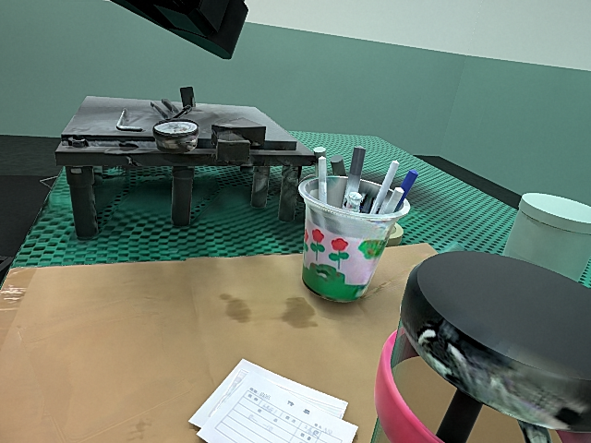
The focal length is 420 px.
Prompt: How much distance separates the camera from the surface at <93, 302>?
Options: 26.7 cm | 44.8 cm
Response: 44.8 cm

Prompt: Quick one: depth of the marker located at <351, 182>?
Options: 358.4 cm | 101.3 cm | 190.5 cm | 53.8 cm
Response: 53.8 cm

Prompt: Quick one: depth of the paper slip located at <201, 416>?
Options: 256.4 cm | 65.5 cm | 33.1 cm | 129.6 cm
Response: 33.1 cm

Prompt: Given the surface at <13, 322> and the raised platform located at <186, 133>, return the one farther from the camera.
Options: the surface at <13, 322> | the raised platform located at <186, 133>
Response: the raised platform located at <186, 133>

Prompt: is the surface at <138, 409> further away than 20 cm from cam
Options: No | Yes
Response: Yes

